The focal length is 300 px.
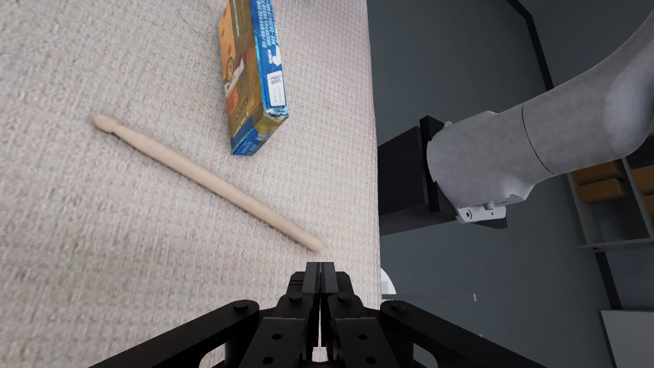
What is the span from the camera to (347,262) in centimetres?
35.6

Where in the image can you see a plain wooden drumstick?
(308,241)

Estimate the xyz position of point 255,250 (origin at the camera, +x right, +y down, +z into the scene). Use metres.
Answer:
(-0.070, 0.066, 0.297)

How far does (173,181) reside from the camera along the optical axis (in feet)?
0.894

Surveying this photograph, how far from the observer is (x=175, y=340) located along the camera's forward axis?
8.4 cm

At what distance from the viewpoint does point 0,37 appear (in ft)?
0.760

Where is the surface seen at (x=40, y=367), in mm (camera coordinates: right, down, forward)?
(-185, 119, 195)

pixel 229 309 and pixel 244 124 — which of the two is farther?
pixel 244 124

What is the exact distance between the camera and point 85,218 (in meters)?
0.230

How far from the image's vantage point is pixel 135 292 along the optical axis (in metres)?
0.234

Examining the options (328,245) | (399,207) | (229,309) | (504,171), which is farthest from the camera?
(399,207)

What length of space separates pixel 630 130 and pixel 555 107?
73 mm

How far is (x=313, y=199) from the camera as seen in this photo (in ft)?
1.162

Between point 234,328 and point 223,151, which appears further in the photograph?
point 223,151

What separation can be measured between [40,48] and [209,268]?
0.225m

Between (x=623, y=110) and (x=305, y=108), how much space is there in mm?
348

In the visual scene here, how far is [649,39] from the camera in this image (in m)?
0.303

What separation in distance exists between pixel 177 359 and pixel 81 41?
306 millimetres
